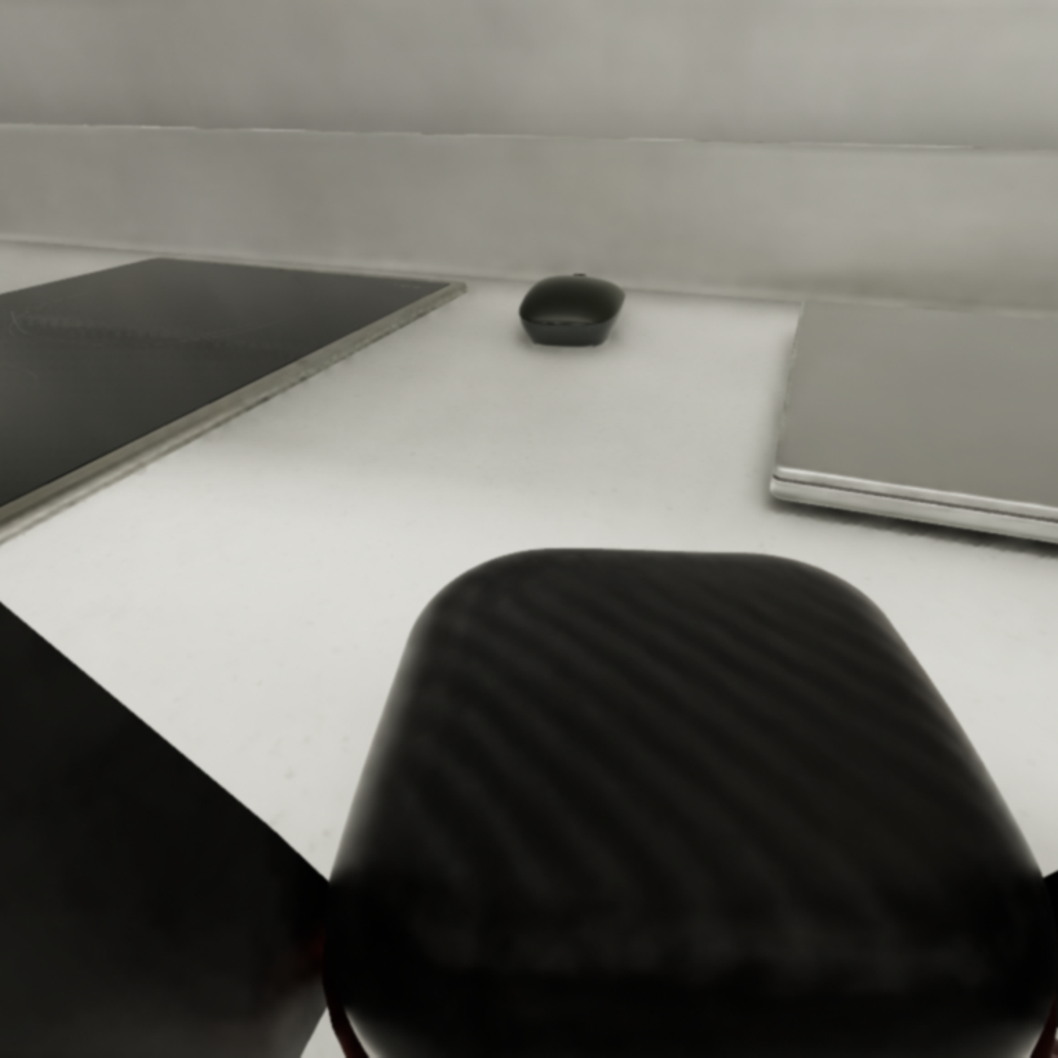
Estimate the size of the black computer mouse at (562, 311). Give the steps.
Physical span: about 6.1 cm
Edge pixels: (519, 311), (620, 311)
Span in pixels = 620 - 519 = 101 px
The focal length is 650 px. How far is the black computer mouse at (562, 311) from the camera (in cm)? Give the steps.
Depth = focal length * physical span / span in pixels = 650 * 6.1 / 101 = 39.3 cm
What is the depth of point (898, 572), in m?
0.21
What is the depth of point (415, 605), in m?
0.19
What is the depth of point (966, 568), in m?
0.21
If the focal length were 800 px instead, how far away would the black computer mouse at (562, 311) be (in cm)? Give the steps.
Depth = focal length * physical span / span in pixels = 800 * 6.1 / 101 = 48.3 cm
